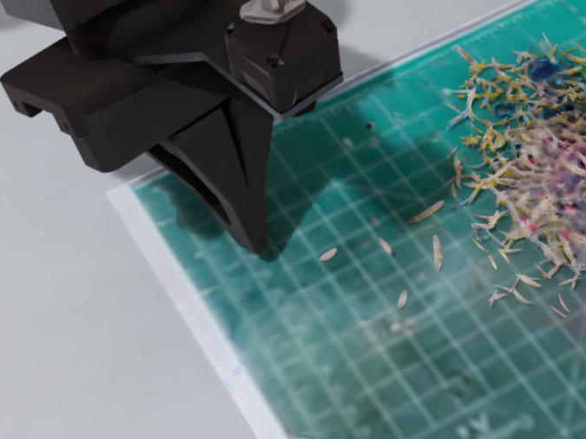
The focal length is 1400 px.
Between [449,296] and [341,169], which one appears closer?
[449,296]

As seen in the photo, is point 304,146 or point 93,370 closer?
point 93,370

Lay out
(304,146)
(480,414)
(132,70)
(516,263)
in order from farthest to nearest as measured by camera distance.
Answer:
(304,146)
(516,263)
(480,414)
(132,70)

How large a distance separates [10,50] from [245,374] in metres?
0.202

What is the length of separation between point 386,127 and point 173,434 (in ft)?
0.529

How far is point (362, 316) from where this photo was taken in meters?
0.530

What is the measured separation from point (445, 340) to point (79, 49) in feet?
0.563

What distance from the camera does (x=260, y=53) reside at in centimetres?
40.4

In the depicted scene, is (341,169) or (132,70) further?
(341,169)

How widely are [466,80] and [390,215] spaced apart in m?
0.078

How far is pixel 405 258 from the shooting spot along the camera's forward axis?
545 millimetres

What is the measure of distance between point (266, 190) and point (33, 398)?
12.6cm

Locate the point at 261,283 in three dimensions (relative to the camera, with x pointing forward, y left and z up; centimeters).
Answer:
(54.1, 1.2, -2.5)

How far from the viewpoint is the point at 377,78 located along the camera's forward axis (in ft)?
1.967

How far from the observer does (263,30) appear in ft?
1.346

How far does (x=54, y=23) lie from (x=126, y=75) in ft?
0.094

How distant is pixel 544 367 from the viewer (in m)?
0.513

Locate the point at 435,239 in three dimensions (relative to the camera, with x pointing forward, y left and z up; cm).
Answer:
(54.7, -5.5, -0.8)

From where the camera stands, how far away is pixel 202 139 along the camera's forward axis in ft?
1.569

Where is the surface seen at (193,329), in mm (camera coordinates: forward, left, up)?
(532, 38, -42)

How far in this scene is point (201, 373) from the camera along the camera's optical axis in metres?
0.522

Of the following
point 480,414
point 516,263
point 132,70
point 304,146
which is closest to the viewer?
point 132,70

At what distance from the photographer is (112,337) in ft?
1.749
